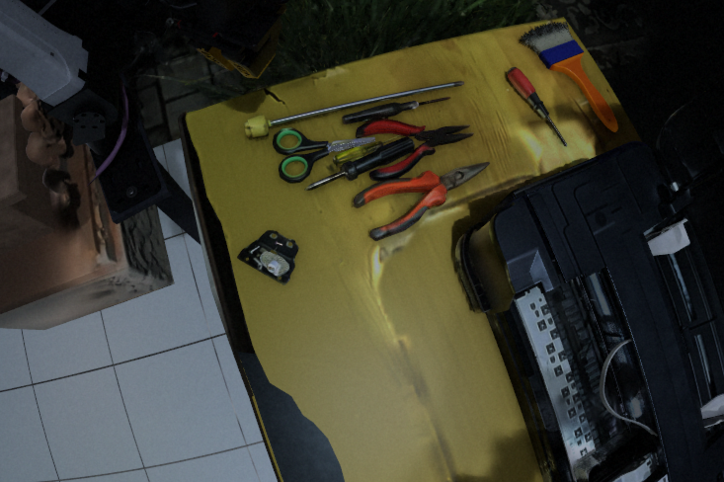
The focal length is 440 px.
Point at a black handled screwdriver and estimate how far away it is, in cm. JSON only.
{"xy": [350, 167], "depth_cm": 49.6}
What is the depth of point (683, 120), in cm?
34.3
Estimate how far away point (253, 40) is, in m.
0.352
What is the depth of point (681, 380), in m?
0.307
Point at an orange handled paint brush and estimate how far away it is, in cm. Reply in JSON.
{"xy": [568, 53], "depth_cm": 55.1}
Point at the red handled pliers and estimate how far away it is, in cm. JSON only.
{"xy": [427, 148], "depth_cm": 51.1}
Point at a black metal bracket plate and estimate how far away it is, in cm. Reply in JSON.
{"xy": [253, 260], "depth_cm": 48.6}
